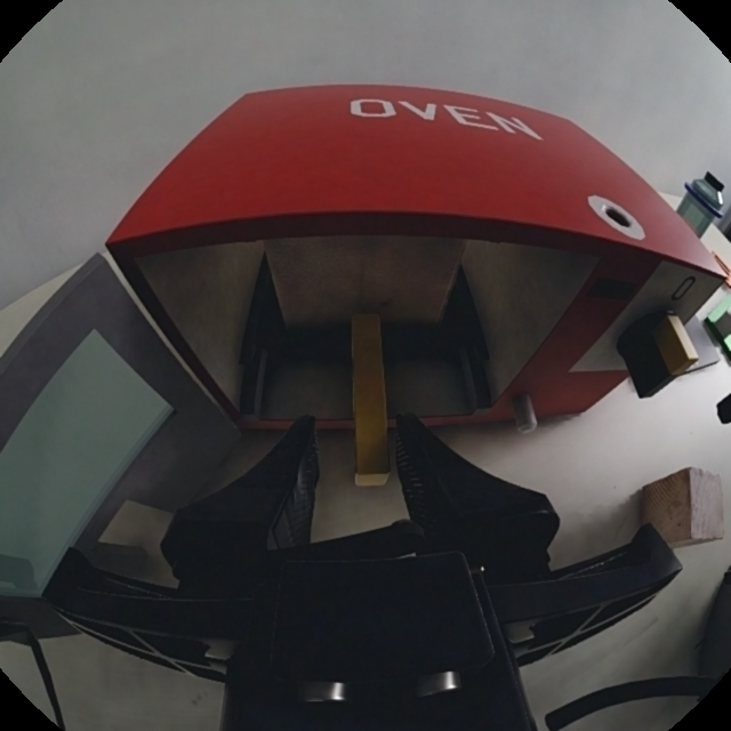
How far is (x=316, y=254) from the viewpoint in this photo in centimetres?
12.0

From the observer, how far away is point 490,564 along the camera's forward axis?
60 millimetres

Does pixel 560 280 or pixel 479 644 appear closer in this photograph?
pixel 479 644

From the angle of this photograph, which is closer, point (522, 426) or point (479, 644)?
point (479, 644)

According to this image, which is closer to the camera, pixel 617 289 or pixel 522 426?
pixel 617 289

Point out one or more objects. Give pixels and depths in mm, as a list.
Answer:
- flask (698, 202): 196 mm
- small wooden cube (693, 499): 95 mm
- oven (535, 300): 103 mm
- tray (364, 327): 137 mm

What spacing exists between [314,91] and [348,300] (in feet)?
0.358

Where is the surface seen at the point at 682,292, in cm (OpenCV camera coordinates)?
(10.9, -2.5, 7.3)

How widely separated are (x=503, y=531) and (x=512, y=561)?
14mm

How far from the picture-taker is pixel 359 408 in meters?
0.118

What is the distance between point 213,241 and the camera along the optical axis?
0.061m

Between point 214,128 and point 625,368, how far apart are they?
0.662ft

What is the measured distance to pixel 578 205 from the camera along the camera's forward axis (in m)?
0.067

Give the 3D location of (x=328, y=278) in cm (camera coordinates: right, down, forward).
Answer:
(-1.5, -3.6, 13.2)

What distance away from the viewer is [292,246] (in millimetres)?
116

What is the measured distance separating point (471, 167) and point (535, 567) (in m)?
0.101

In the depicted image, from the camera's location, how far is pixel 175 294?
0.083 m

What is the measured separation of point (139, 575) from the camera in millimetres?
112
